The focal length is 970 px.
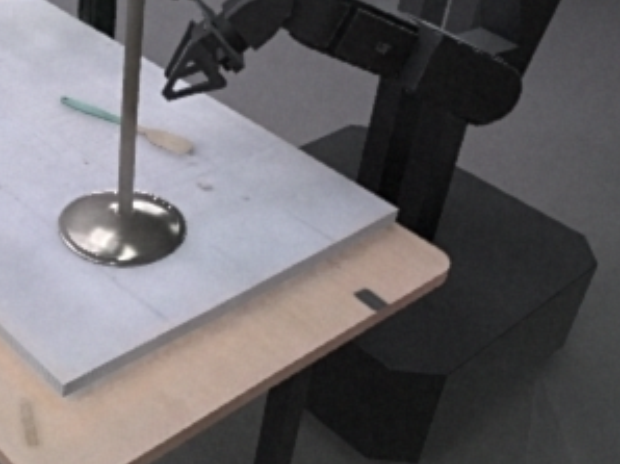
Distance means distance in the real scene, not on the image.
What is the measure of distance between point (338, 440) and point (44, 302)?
863 mm

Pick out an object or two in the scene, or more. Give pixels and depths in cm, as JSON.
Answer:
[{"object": "steel utensil stand", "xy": [138, 223], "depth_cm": 109.7}]

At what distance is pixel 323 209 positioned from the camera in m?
1.22

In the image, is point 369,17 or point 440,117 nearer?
point 369,17

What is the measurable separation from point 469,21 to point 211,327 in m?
0.76

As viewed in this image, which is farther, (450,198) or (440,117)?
(450,198)

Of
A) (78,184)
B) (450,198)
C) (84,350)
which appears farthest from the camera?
(450,198)

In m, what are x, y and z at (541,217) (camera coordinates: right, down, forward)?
(0.452, -0.030, 1.982)

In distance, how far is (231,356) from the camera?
100.5cm

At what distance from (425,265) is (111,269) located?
1.254ft

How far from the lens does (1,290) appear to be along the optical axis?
1000mm

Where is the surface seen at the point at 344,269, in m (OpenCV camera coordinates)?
(0.039, 0.044, 1.160)

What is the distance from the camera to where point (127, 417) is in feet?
3.00

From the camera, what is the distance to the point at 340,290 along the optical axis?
1.13 m

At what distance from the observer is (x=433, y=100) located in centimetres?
124.8

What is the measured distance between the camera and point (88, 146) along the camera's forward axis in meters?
1.25

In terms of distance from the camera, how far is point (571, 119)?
2.89m

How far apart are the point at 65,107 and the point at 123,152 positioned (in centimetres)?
31.6
